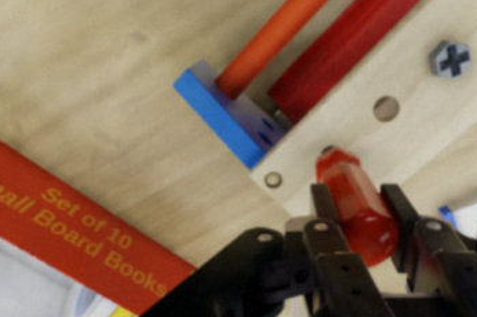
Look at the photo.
You're looking through the wrist camera. How would you move to aim straight at the grey bolt in mm? Just the number. Count right and down as positive.
Answer:
(52, -57)
Advance the TCP 100 mm along its approach direction: would it remain short of the grey bolt?
Answer:
No.
